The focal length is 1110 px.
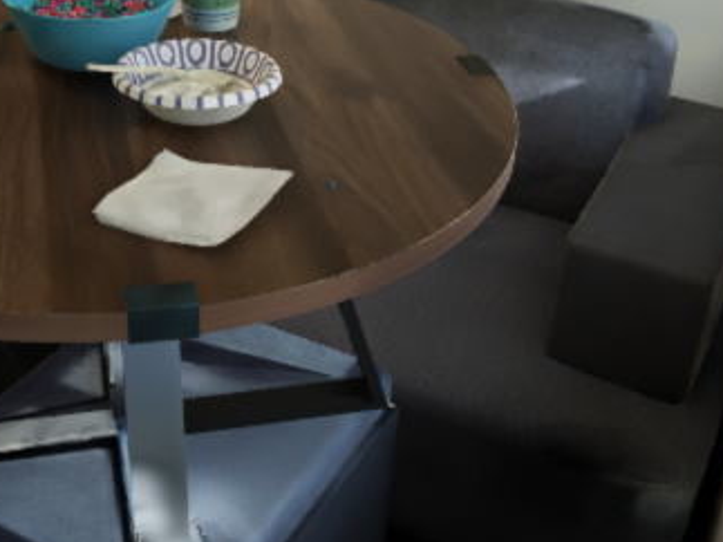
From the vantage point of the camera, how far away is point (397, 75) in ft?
3.70

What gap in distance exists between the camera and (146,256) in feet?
2.65

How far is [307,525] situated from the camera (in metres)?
1.28

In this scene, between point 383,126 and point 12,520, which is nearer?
point 383,126

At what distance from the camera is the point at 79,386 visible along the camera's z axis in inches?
53.33

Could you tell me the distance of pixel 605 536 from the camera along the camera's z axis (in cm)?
175.2

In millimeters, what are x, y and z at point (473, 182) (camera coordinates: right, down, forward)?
(94, -75, 939)

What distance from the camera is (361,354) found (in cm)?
130.4

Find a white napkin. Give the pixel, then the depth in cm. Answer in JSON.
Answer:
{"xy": [168, 189], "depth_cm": 87.0}

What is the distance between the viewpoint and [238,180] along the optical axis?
35.04 inches

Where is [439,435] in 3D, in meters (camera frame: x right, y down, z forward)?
(0.125, 0.264, 1.801)

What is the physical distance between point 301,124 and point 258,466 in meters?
0.43

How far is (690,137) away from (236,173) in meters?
1.38

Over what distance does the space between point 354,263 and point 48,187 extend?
263 millimetres

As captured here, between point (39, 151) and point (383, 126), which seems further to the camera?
point (383, 126)

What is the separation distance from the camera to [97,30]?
103.0 cm

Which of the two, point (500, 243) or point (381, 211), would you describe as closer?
point (381, 211)

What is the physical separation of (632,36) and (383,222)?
4.571 feet

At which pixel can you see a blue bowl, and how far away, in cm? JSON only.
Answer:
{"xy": [92, 41], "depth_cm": 104.1}
